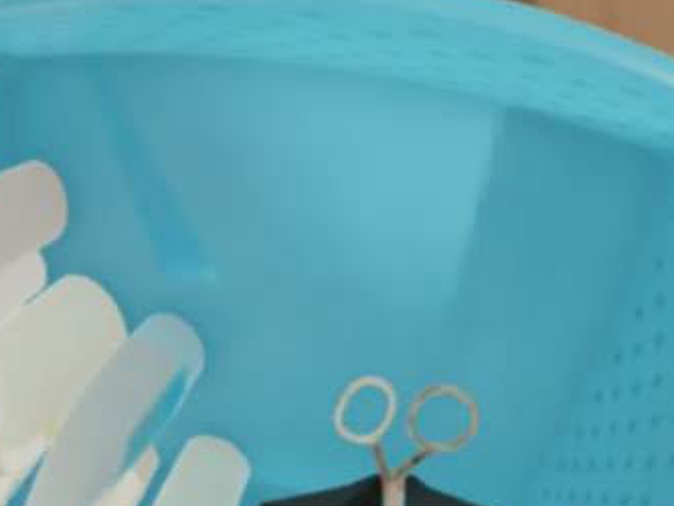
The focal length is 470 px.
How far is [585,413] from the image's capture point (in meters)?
0.16

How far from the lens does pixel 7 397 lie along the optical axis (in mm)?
125

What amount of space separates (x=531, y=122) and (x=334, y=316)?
0.10 meters

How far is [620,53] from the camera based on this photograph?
63 mm

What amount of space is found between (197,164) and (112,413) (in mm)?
88

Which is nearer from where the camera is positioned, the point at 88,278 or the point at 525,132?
the point at 525,132

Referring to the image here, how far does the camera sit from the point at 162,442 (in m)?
0.22

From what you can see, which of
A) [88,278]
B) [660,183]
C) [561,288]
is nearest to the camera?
[660,183]

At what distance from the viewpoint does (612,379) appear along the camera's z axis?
0.15 metres

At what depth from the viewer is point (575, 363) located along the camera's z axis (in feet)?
0.54

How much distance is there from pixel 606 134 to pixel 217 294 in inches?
5.96

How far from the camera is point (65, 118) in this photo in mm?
167

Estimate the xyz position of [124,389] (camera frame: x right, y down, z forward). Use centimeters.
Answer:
(-7.2, 4.2, 14.3)

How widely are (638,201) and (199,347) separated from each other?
0.18m

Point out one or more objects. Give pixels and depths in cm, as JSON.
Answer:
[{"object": "translucent squeeze tube", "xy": [114, 430], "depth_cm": 12.9}]

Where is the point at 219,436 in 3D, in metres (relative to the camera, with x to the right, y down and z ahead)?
(-0.059, 0.085, 0.211)

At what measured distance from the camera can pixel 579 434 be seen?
15.9 centimetres

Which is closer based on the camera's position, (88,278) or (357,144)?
(357,144)
